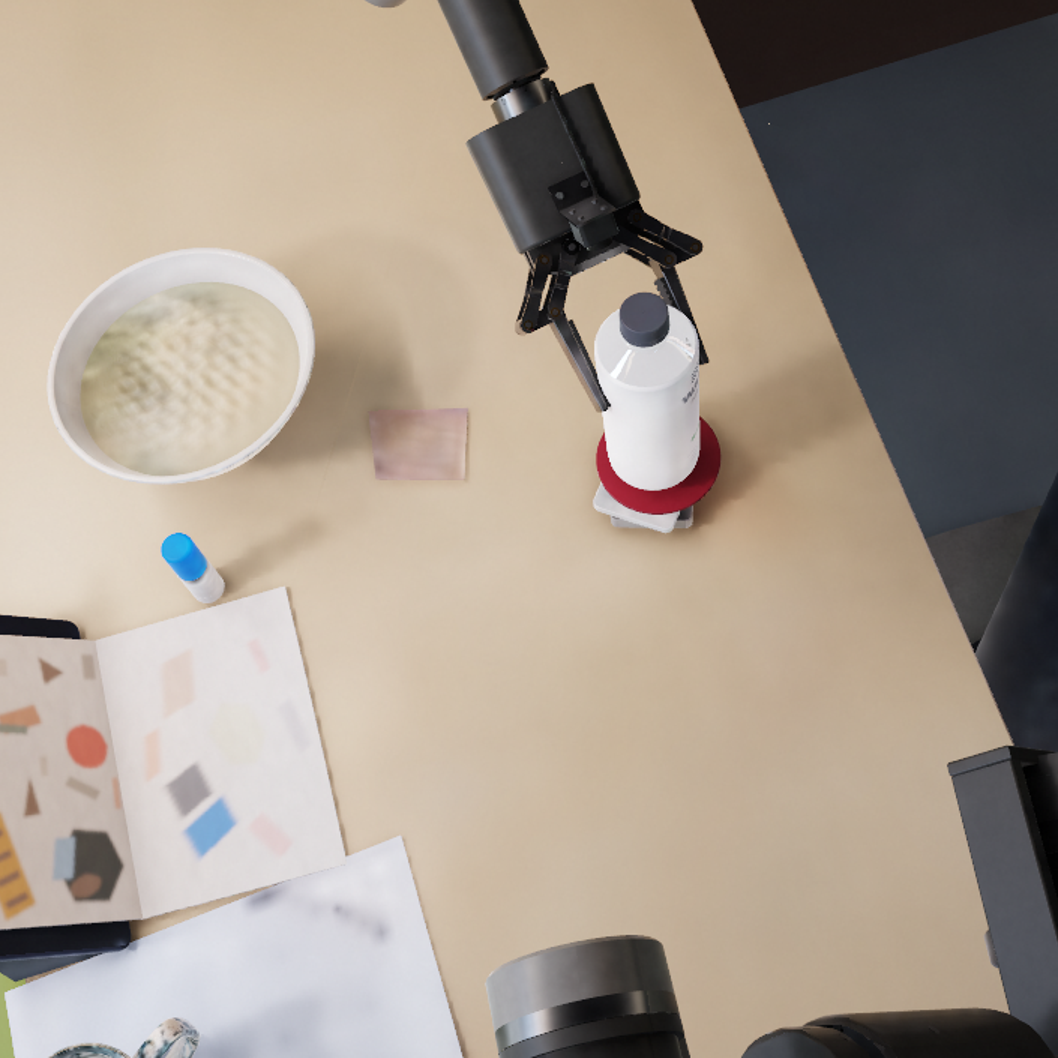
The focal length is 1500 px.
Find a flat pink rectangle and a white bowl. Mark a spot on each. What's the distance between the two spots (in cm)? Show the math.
Flat pink rectangle: pixel (440, 455), depth ≈ 116.7 cm
White bowl: pixel (146, 408), depth ≈ 113.4 cm
Offset in the image plane ≈ 22.5 cm
Depth offset = 116.7 - 113.4 = 3.3 cm
Distance = √(offset in the image plane² + depth offset²) = √(22.5² + 3.3²) = 22.7 cm
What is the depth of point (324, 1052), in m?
0.983
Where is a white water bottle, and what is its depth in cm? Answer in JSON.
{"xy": [646, 399], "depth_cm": 95.6}
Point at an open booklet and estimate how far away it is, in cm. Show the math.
Position in the image: (45, 761)
Opposite edges: (111, 636), (143, 919)
Apparent size = √((143 - 111)² + (919 - 636)²) = 285 px
True size ≈ 21.4 cm
Distance from the camera = focal length · true size / apparent size = 1500 · 21.4 / 285 = 112.6 cm
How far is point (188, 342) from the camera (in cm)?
115.0
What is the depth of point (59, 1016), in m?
1.018
